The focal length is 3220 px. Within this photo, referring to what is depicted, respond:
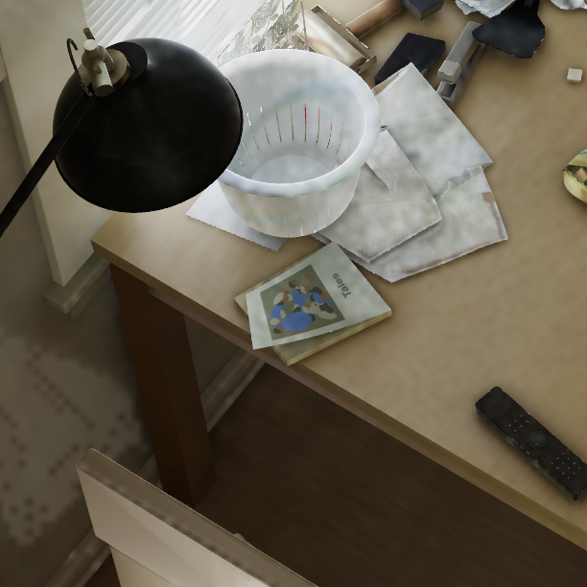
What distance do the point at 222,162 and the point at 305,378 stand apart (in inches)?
22.62

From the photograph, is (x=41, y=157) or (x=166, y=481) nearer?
(x=41, y=157)

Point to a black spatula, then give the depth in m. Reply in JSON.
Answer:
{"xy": [525, 38], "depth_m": 4.529}

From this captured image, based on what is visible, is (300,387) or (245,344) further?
(300,387)

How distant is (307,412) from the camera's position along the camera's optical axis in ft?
16.832

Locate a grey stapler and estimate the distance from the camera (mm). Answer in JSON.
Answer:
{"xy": [462, 56], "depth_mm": 4494}

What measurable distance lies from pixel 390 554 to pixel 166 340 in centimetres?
58.5

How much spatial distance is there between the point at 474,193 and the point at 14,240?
2.088 ft

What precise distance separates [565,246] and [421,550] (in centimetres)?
78.6

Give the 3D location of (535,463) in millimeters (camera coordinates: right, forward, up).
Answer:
(315, 4184, -221)

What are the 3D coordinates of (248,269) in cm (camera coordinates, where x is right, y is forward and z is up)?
(-6.1, 439.3, 3.3)

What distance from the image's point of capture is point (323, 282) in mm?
4351

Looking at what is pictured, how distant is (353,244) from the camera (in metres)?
4.383

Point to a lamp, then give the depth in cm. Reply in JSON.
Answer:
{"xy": [146, 131], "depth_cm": 384.9}

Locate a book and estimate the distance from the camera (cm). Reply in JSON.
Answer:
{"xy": [316, 300], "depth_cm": 433.3}

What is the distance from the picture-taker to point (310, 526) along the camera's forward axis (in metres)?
5.023

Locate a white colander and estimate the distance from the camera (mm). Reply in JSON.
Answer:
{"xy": [301, 188], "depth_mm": 4216}

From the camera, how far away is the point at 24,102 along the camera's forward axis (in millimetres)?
4097

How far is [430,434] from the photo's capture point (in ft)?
13.894

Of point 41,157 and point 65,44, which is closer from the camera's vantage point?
point 41,157

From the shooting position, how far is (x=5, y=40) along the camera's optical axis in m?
3.979

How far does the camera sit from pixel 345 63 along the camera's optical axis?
4517mm
